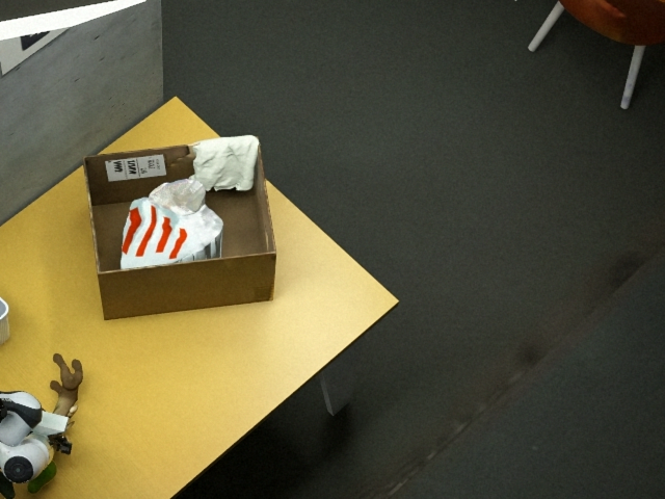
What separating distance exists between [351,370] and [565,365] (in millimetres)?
780

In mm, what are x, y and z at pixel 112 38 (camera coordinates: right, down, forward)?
(-577, -552, 4461)

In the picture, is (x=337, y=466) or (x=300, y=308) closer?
(x=300, y=308)

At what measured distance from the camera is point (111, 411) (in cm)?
444.5

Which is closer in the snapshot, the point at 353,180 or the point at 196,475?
the point at 196,475

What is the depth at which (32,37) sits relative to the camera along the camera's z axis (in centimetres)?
415.6

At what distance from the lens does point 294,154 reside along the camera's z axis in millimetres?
5770

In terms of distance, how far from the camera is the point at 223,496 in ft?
16.89

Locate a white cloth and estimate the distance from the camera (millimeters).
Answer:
(227, 157), 4573 millimeters

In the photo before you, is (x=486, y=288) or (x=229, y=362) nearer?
(x=229, y=362)

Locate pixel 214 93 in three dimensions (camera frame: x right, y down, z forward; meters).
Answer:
(-0.407, -0.540, 5.867)

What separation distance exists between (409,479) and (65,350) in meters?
1.26

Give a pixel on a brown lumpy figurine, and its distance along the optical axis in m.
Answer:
[69,381], 4.377 m

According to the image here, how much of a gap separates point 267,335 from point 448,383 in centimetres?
99.0

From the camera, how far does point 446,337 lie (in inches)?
215.53

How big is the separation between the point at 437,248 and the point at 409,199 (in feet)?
0.69

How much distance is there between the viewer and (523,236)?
223.74 inches

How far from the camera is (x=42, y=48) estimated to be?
4.23 metres

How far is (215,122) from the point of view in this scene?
580.9 cm
